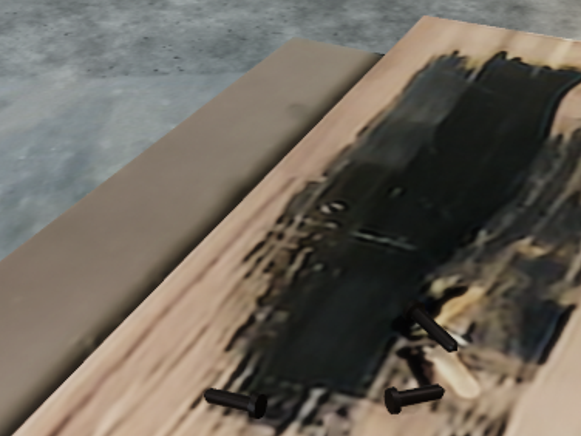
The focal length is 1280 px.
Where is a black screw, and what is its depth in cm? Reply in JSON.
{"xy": [221, 398], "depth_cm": 30.4}
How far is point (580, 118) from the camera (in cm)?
41.8
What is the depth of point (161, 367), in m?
0.320
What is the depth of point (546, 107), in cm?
42.4
